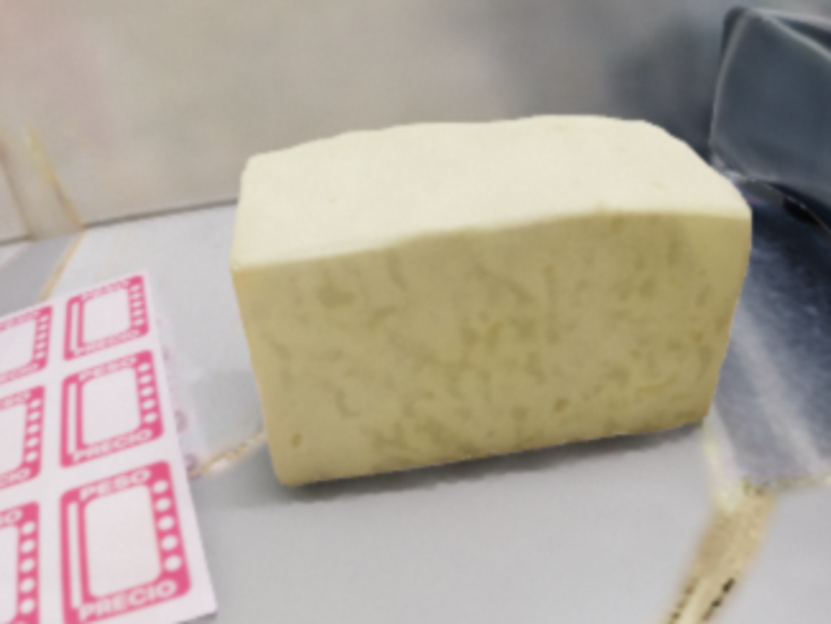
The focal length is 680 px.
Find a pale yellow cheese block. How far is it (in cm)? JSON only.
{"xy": [412, 341], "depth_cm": 14.0}
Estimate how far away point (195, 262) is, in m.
0.265
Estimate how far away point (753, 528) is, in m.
0.138
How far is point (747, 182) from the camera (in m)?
0.267
